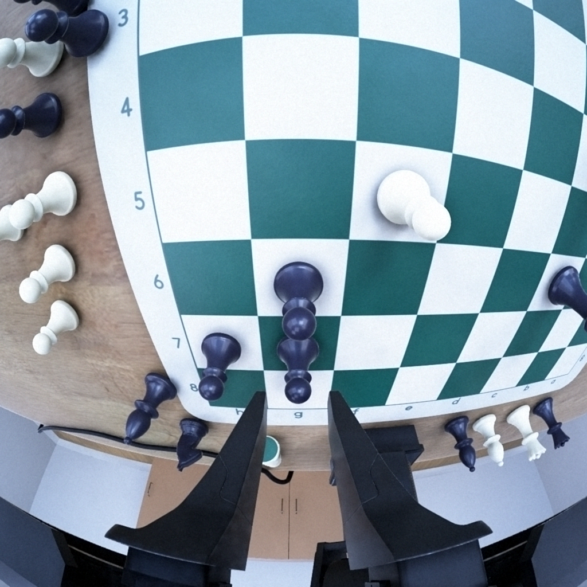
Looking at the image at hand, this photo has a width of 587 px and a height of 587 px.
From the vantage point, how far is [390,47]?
2.73 inches

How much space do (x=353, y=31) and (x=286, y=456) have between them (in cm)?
27.8

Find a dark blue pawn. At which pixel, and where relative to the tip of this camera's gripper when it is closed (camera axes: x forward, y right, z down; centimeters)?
(296, 391), offset (-0.1, 0.0, -0.3)

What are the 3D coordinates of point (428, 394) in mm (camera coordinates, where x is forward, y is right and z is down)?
(172, 90, 67)

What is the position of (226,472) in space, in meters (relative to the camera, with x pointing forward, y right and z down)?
(0.075, -0.020, 0.054)

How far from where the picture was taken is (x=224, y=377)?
125mm

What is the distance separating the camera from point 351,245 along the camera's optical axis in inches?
4.45

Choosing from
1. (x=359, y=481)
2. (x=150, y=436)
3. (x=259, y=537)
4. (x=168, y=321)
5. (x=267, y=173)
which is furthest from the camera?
(x=259, y=537)

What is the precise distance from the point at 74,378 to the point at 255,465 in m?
0.180

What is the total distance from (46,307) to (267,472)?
9.12 inches

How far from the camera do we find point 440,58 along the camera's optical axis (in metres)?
0.070

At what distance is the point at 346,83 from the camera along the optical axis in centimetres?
7.8

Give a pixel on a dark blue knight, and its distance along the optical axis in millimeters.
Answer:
(184, 453), 170 millimeters

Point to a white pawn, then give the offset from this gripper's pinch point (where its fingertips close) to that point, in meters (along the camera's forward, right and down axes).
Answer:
(34, 207), offset (-0.038, -0.102, -0.077)

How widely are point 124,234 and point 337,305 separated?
10.0cm

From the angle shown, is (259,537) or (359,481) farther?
(259,537)

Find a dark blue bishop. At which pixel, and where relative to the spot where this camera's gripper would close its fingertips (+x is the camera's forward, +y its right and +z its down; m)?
(156,394), offset (0.037, -0.083, 0.017)

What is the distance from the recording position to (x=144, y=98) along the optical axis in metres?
0.079

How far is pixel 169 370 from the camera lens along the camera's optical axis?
0.517 ft

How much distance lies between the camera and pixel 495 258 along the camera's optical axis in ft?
0.375

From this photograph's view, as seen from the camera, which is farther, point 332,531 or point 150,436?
point 332,531
